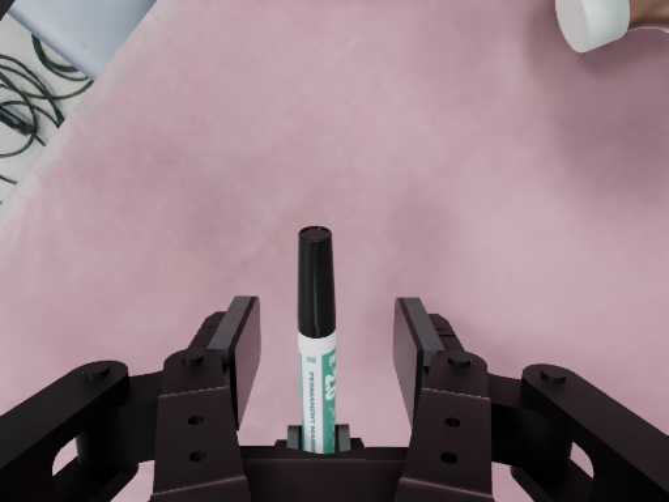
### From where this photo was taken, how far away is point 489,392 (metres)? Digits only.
0.110

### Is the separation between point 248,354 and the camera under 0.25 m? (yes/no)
yes

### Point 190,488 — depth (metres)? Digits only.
0.066

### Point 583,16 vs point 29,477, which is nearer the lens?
point 29,477

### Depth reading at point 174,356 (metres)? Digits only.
0.114

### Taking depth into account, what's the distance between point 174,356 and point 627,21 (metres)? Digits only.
0.206

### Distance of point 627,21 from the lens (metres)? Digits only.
0.200

